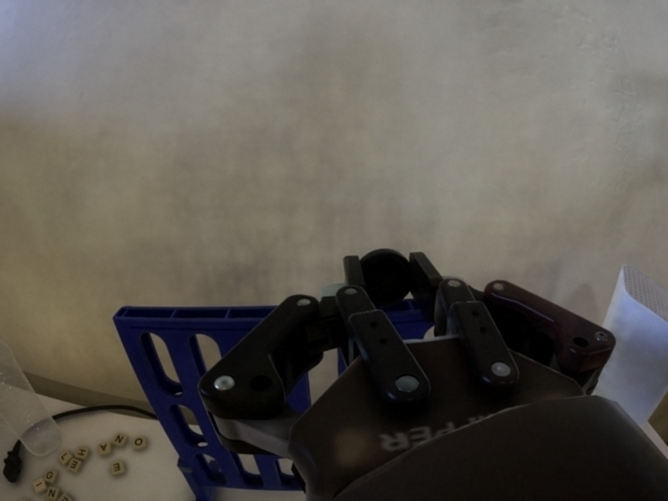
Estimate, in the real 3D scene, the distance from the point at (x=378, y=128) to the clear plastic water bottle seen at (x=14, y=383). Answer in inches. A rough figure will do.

20 in

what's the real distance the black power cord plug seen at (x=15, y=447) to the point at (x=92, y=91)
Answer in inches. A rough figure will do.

19 in

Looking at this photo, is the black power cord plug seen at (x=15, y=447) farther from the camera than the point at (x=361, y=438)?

yes

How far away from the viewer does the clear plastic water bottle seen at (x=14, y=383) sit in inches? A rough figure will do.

9 in

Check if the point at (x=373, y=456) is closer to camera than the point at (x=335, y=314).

yes

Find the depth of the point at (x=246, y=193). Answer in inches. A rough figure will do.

13 in

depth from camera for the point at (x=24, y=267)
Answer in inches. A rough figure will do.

14 in

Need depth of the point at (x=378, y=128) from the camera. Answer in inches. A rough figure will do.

12 in

